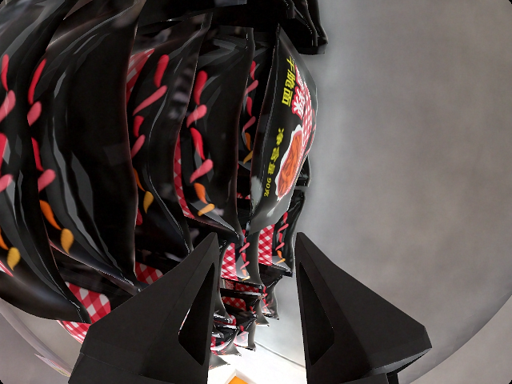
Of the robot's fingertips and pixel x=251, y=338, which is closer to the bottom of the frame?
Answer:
Pixel x=251, y=338
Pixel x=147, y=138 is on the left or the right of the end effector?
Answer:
Left
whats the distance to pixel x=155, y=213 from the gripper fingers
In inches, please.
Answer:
2 inches
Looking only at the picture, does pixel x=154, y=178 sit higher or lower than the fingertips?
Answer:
Higher
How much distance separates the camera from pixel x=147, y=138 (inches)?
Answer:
4 inches
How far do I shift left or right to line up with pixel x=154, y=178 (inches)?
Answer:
2 inches left
